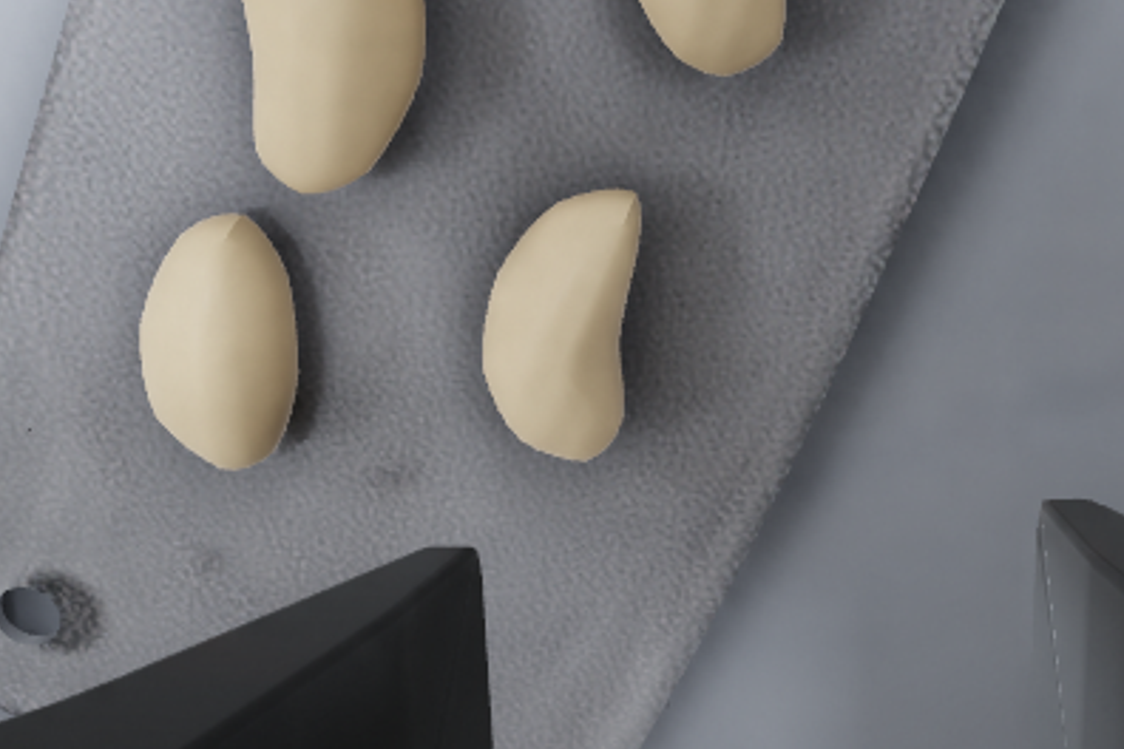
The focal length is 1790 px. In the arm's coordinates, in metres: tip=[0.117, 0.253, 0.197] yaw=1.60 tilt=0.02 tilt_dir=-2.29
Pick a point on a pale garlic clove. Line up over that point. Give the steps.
Pale garlic clove: at (324, 21)
Spot straight below the gripper: (808, 91)
Offset right in the image ≈ -0.048 m
Offset up in the image ≈ 0.010 m
Image right, in the arm's axes = (cos(yaw), sin(yaw)) = (cos(1.60), sin(1.60)) = (-0.029, 1.000)
Image up, in the arm's axes = (-sin(yaw), cos(yaw)) = (-1.000, -0.029)
Move = offset right × image right + offset up × image up = -0.048 × (-0.029, 1.000) + 0.010 × (-1.000, -0.029) = (-0.009, -0.048) m
New position = tip + move = (0.117, 0.253) + (-0.009, -0.048) = (0.108, 0.205) m
Distance to move = √((-0.009)² + (-0.048)²) = 0.049 m
Lined up to begin with (within 0.02 m)? 0.049 ≥ 0.02, so no
